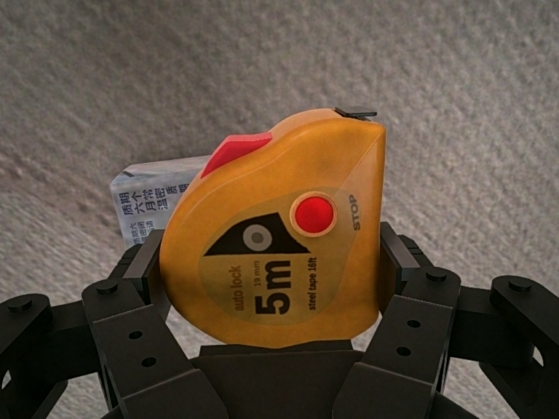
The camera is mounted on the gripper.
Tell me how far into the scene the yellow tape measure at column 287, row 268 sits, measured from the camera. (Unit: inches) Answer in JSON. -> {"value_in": 5.0}
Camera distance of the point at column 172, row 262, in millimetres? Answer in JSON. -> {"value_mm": 123}
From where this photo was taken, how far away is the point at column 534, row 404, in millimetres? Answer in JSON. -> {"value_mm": 92}
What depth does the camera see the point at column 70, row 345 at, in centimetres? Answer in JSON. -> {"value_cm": 10.3}
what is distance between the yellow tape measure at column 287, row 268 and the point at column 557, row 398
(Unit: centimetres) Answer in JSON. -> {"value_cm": 6.9}
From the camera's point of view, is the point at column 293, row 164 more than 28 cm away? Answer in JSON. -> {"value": false}
